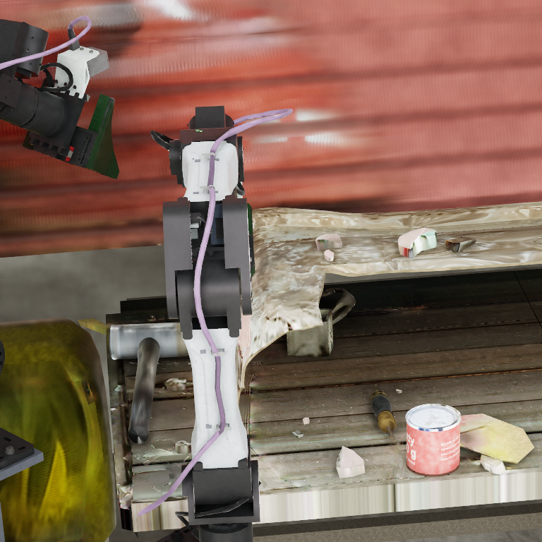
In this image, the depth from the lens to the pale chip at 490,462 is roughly 2.52 metres.
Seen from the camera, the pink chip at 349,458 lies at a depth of 2.54 metres.
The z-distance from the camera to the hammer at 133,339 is 2.84 metres.
